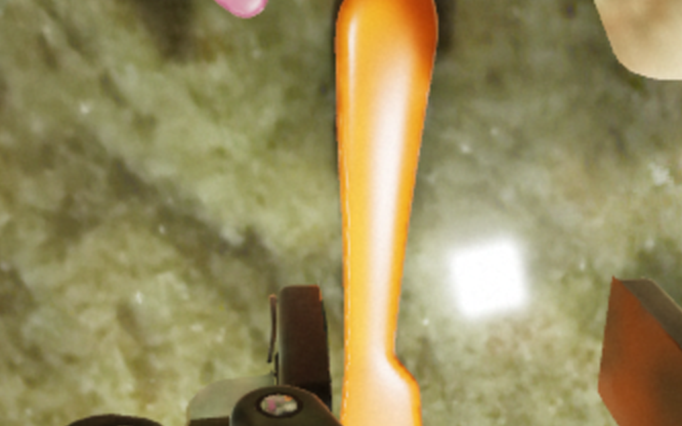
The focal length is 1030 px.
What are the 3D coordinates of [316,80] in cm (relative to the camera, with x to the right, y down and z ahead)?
(-0.6, -3.0, 23.5)

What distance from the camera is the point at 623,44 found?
199 millimetres

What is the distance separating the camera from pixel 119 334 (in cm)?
25.2

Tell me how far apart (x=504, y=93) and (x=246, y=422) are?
5.58 inches

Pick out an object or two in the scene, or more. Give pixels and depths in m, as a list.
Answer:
- orange knife [381, 44]: 0.225 m

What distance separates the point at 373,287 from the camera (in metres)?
0.25

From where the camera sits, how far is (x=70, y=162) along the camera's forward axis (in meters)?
0.24

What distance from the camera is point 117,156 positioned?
23.7 cm

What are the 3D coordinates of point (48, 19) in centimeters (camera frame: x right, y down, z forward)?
(-6.4, -4.2, 22.5)

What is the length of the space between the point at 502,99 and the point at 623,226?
0.04 m

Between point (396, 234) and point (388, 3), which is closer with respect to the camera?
point (388, 3)

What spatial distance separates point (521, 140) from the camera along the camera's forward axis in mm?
243

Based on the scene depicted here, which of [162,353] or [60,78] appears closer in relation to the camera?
[60,78]

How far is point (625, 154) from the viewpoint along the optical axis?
246 millimetres

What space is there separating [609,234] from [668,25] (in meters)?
0.08

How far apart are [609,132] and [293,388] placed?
0.474ft

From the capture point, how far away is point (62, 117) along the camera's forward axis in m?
0.23
